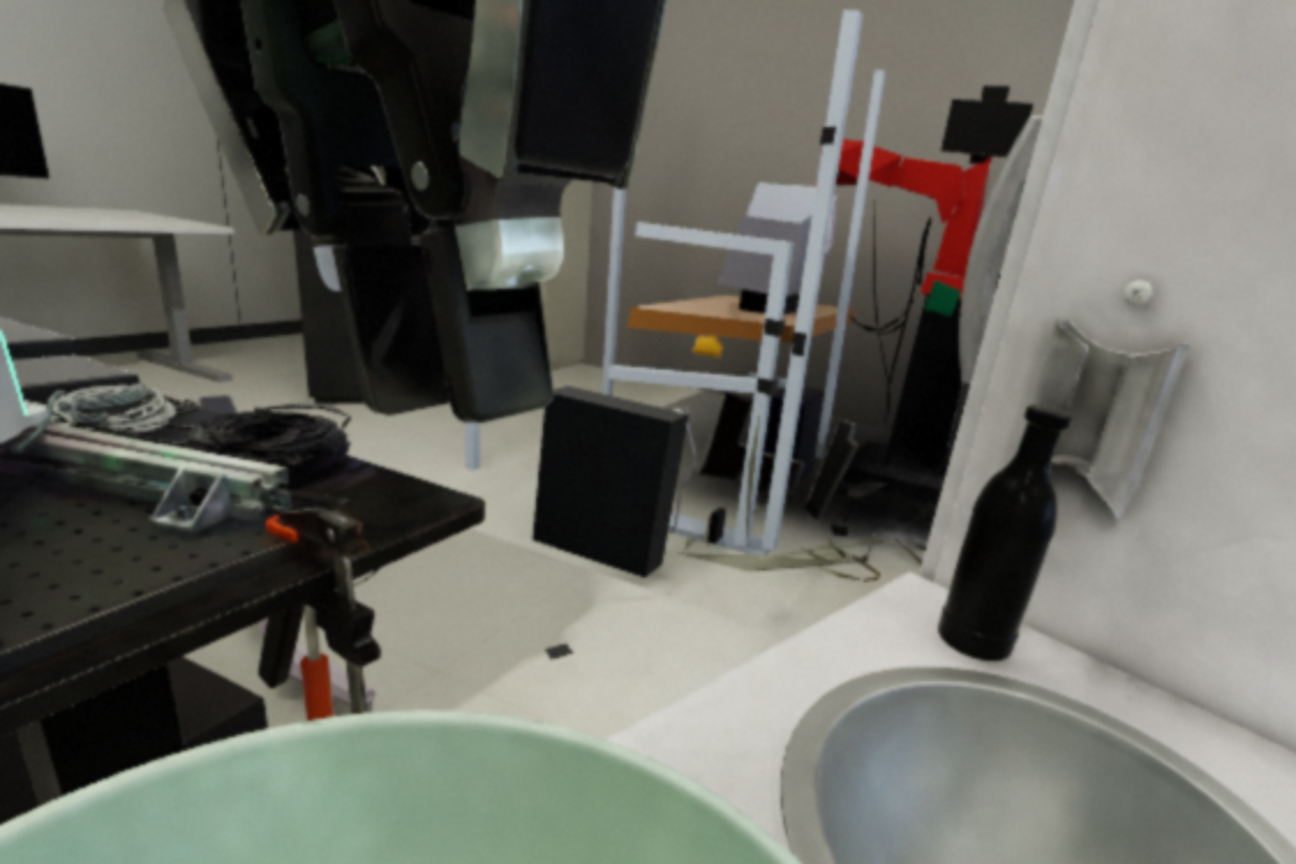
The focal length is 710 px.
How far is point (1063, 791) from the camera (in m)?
0.27
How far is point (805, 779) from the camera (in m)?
0.22
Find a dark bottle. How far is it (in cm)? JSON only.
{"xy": [992, 537], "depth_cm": 28.2}
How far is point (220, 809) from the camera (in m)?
0.10
